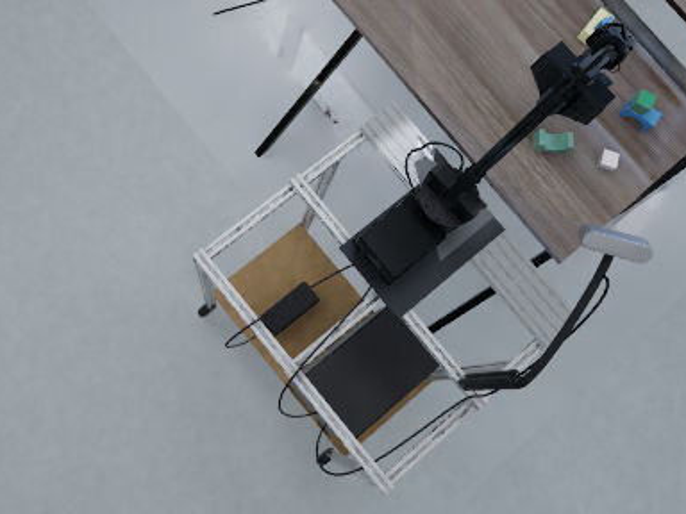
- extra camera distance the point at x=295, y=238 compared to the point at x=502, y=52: 1.4 feet
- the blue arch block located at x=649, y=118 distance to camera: 4.4 feet
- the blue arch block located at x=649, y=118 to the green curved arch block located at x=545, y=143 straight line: 0.6 feet
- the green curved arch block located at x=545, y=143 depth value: 4.3 feet
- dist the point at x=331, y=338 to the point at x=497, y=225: 1.1 feet
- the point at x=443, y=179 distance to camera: 3.8 feet
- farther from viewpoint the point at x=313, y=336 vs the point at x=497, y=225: the point at x=313, y=336
